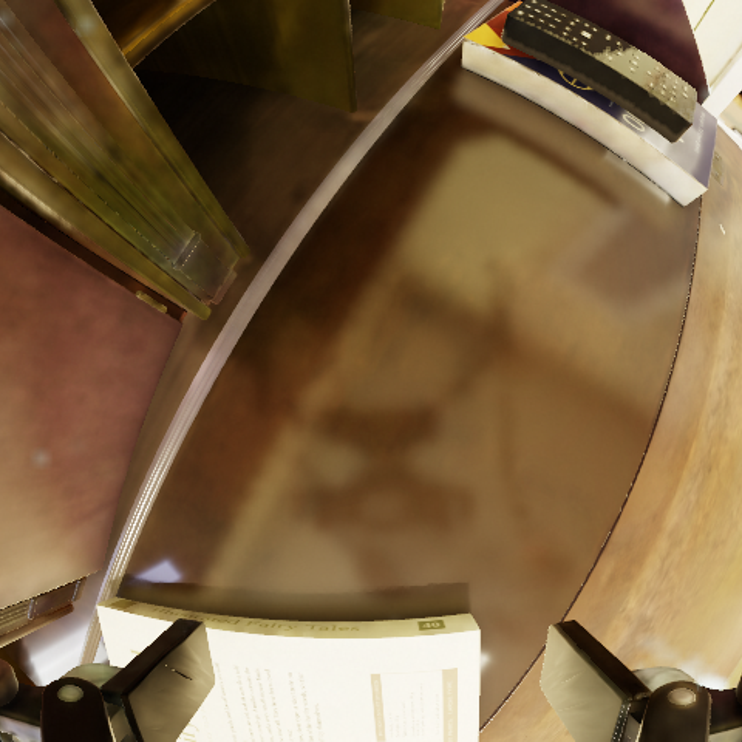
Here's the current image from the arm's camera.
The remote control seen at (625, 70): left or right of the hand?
The answer is right.
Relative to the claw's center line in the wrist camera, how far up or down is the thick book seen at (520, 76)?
Should be 286 millimetres up.
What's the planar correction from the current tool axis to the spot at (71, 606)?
About 189 millimetres left and 59 millimetres down.
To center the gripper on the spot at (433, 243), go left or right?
Right, judging by the image.
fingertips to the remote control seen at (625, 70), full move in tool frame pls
It's 153 millimetres right, 270 millimetres up and 31 millimetres forward.
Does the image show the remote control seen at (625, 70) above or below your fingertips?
In the image, the remote control seen at (625, 70) is above the fingertips.
